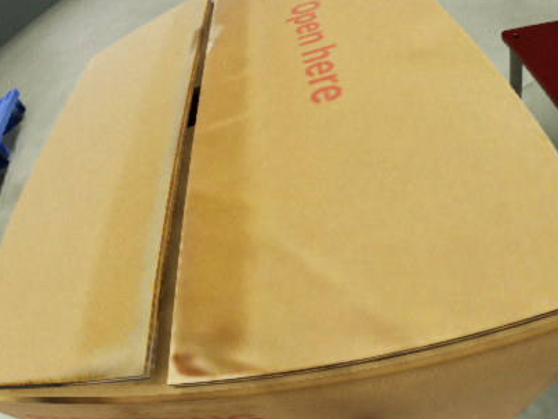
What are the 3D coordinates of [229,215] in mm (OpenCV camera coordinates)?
(-19, 2, 155)

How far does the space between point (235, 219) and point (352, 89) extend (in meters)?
0.080

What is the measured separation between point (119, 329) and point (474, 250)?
0.396 ft

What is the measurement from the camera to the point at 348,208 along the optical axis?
13.9cm

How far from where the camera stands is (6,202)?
4.181 feet

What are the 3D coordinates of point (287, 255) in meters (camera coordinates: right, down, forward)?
(0.003, 0.015, 0.135)

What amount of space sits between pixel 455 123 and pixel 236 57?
0.453ft

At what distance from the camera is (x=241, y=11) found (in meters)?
0.276

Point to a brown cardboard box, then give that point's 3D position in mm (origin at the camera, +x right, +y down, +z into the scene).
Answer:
(301,226), at (8, 6, 141)

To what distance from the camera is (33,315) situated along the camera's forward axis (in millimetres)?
162

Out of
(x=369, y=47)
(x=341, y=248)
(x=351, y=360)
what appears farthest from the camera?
(x=369, y=47)

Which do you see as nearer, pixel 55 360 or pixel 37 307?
pixel 55 360

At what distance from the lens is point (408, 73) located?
0.172 m

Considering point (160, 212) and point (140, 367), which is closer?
point (140, 367)

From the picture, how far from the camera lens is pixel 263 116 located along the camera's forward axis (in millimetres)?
186

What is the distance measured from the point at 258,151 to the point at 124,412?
0.122 metres

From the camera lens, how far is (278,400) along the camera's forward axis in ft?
0.410

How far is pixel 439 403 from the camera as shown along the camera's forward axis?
14.9cm
